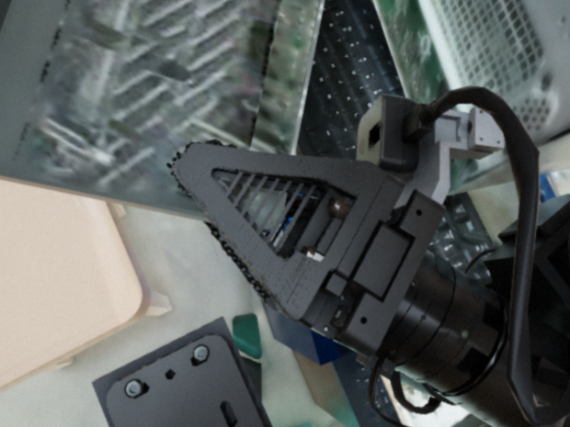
Along the optical axis, the spot at pixel column 444, row 51 is offset behind the spot at pixel column 343, row 307 by 11 cm.
A string stretched from the spot at pixel column 89, row 125 to the spot at pixel column 484, row 358 would measure 22 cm.
Of the spot at pixel column 370, row 215 and the spot at pixel column 437, row 86, the camera is farther from the spot at pixel column 437, row 86.
